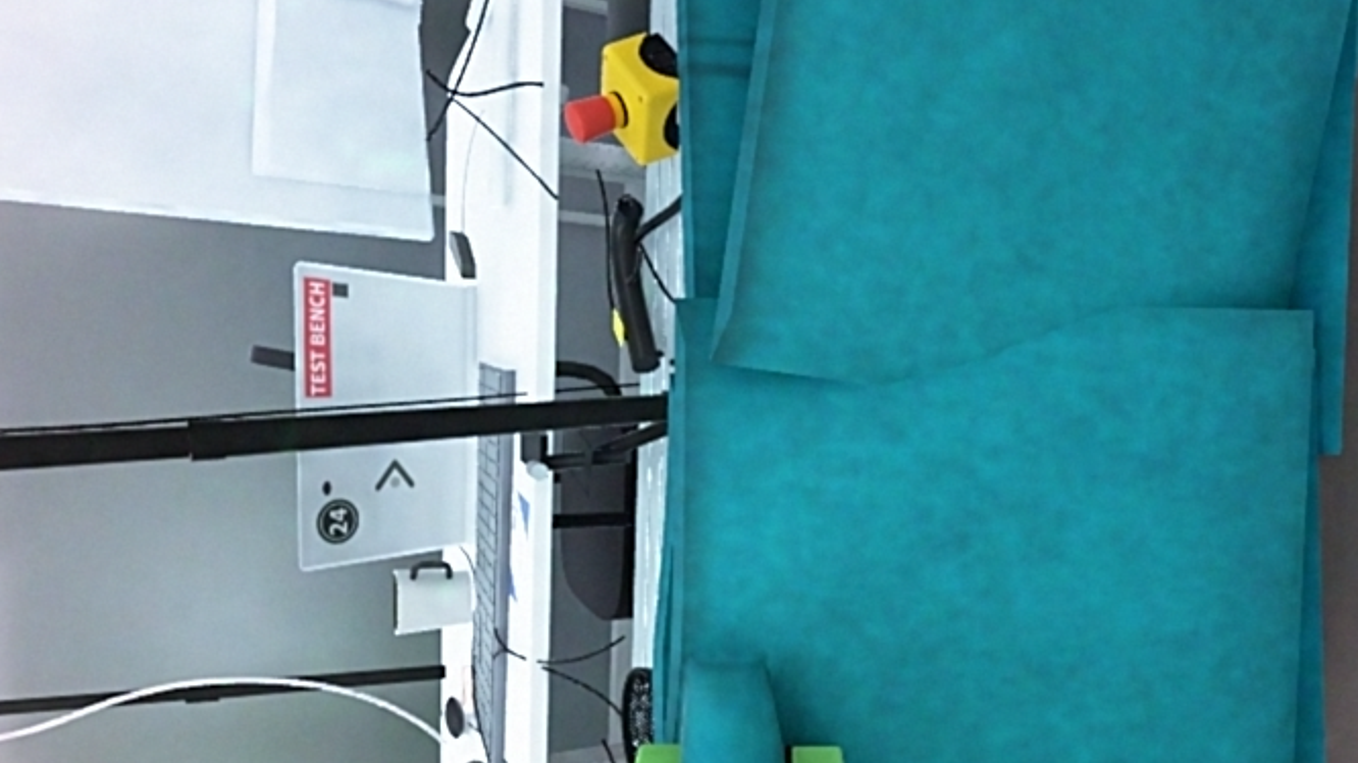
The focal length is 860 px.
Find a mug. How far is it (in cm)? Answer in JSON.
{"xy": [441, 590], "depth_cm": 115.9}
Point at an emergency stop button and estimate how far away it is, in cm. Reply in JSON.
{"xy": [633, 66], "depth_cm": 71.8}
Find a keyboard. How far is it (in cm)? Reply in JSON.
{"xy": [496, 606], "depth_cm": 95.8}
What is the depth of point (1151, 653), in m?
0.113
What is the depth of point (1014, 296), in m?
0.108
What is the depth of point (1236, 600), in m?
0.114
